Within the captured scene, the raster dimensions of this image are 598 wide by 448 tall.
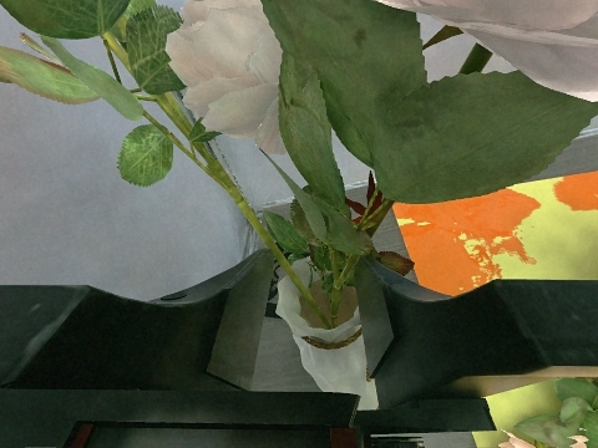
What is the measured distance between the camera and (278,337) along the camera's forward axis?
0.397 m

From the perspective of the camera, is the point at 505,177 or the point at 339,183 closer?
the point at 505,177

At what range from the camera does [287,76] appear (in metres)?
0.081

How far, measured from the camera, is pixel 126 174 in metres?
0.110

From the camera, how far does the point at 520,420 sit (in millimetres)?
234

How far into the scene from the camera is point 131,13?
12.3 centimetres

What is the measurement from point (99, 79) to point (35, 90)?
0.081 ft

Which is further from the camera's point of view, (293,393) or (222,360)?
(222,360)

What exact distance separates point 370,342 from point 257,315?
0.056 meters

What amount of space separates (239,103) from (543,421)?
384 millimetres

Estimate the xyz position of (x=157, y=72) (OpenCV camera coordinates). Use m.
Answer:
(-0.051, -0.057, 0.096)

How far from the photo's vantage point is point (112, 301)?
4.2 centimetres

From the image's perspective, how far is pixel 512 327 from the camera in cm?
2.9

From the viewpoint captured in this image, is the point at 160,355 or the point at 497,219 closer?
the point at 160,355

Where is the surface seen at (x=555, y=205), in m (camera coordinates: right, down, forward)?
(0.517, -0.036, 0.406)

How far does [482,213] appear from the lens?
1.460 feet

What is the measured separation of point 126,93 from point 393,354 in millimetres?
127
